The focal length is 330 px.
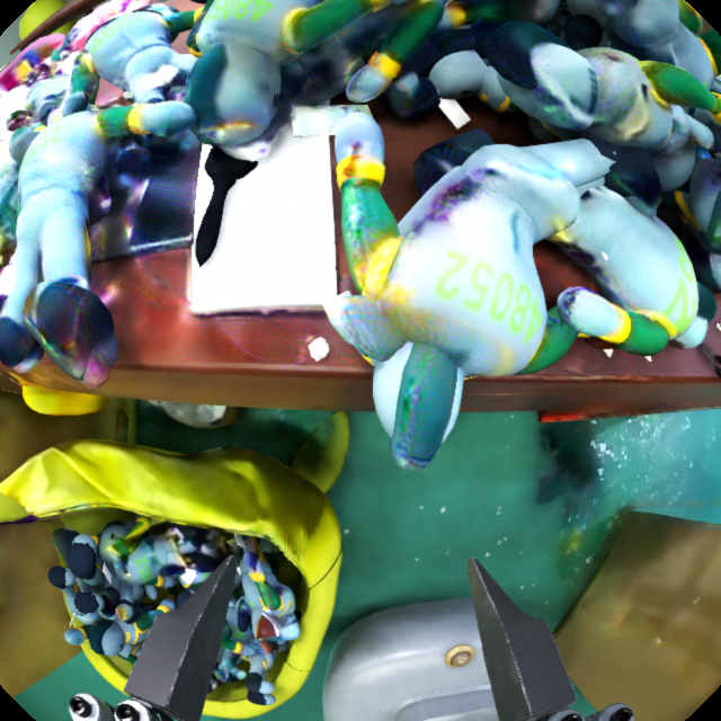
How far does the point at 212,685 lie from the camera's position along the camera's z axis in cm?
39.4

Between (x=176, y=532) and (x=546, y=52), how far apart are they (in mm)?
753

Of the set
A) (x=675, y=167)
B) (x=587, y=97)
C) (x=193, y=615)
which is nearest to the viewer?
(x=193, y=615)

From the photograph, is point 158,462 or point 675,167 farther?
point 158,462

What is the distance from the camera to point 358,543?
75.7 cm

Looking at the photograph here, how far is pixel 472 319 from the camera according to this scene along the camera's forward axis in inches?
5.12

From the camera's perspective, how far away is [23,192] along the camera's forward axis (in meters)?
0.121

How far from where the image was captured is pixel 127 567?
399mm

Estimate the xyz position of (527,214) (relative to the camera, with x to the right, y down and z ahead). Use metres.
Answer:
(0.087, -0.076, 0.147)

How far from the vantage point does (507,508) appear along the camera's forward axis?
773 millimetres

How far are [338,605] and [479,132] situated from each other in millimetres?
974

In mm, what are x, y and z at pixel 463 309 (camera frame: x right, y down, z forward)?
(42, -21, 130)

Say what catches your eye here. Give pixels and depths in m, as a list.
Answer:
- black brush (231,171): 0.209 m

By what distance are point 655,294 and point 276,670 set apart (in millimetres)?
887

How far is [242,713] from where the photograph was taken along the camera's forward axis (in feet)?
1.229

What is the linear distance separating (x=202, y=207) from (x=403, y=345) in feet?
0.606

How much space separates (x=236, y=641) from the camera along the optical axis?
0.441m

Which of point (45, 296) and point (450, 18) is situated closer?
point (45, 296)
